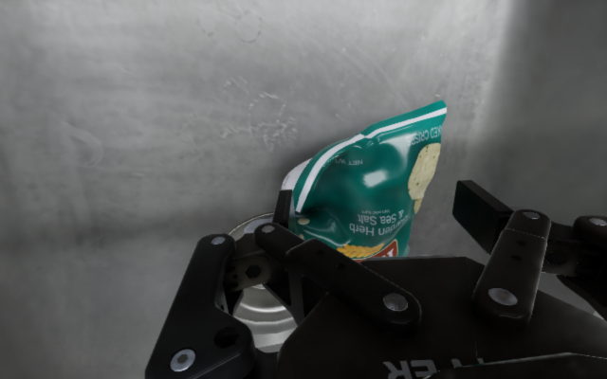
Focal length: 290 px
With 11 centimetres more along my pointing direction, would I still be short of the spot at (253, 116)?
Answer:
no
How much further along its pointing direction must the tool tip go to reach the level of the spot at (423, 56)? Roughly is fine. Don't use digits.
Answer:
eight centimetres
To aim at the spot at (253, 116), where should the TCP go, across and up or down? Roughly is fine. Don't use digits.
Answer:
left by seven centimetres, up by three centimetres
Before grasping the spot at (423, 56), does the gripper need to go left?
Answer:
no
